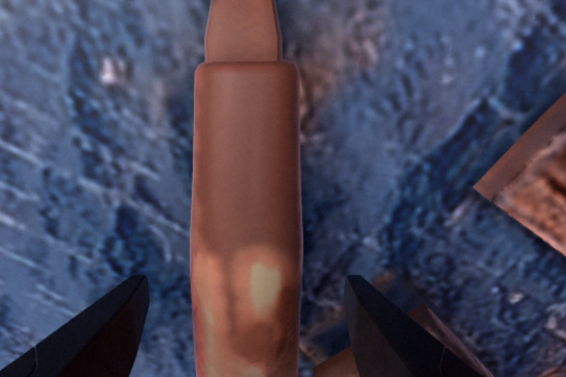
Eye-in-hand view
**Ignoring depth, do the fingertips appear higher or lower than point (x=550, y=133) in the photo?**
lower

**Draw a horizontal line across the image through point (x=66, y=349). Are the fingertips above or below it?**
above

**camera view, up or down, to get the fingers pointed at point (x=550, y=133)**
up

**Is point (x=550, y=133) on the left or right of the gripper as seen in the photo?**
right

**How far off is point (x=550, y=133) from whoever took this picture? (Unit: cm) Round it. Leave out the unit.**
11

